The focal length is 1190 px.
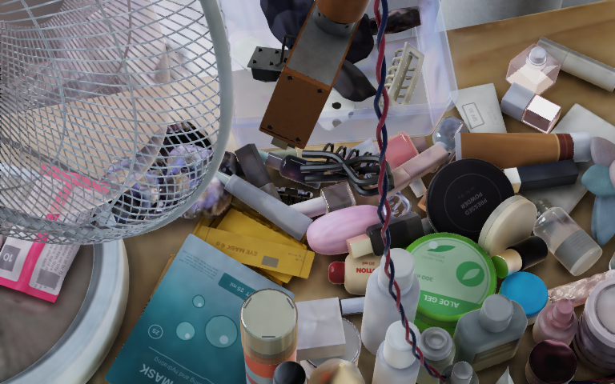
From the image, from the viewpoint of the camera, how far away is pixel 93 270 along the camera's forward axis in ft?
3.782

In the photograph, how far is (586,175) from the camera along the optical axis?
1225mm

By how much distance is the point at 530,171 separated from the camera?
1.249 m

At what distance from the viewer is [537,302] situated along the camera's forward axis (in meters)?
1.172

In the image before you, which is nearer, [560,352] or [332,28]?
[332,28]

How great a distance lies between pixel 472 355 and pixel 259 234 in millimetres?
255

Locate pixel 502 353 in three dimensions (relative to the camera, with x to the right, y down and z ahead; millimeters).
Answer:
(188, 155, 1142)

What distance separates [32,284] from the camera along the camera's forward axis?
44.90 inches

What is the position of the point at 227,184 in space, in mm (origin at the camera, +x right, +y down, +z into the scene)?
(-83, -8, 1217)

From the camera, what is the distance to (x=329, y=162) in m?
1.236

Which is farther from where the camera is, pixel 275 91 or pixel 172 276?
pixel 172 276

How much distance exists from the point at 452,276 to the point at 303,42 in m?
0.311

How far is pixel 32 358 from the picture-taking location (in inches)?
43.66

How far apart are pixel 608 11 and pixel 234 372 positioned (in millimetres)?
626

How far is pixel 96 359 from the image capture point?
3.764 ft

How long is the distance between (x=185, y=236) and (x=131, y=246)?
0.056m

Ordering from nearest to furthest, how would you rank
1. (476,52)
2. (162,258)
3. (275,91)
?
1. (275,91)
2. (162,258)
3. (476,52)
